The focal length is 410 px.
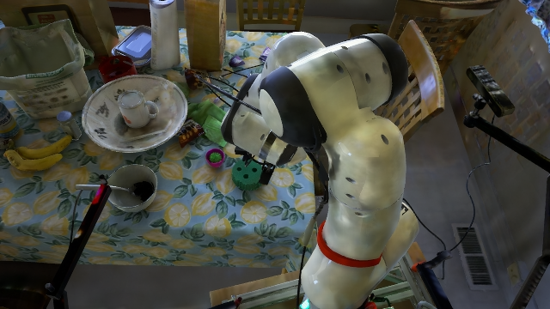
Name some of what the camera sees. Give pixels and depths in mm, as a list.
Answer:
- white mug (134, 118): 1310 mm
- white bowl (118, 178): 1202 mm
- large white dish (106, 128): 1333 mm
- bananas (33, 155): 1241 mm
- chair (427, 67): 1371 mm
- red round container (106, 71): 1470 mm

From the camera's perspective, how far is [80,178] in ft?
4.073

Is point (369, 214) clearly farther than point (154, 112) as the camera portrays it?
No

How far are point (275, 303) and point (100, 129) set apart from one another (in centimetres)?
78.4

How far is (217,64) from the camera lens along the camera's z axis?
150.3cm

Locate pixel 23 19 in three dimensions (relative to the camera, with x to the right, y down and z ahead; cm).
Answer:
(-81.9, -44.1, 132.2)

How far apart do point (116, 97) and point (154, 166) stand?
1.021 feet

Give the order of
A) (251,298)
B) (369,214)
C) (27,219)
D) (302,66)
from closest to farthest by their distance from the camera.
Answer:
(302,66), (369,214), (251,298), (27,219)

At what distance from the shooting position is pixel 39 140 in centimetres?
131.5

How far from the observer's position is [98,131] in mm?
1302

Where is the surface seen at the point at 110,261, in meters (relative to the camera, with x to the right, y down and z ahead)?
(-0.549, 0.357, 1.354)

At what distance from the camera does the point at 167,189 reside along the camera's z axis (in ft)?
4.049

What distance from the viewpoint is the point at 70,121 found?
4.113 feet

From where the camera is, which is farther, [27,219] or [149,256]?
[149,256]

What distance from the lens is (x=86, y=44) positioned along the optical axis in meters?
1.389

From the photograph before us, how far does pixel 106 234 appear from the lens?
1172mm

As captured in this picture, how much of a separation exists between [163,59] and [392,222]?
1128 mm

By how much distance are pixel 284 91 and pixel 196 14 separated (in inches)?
38.04
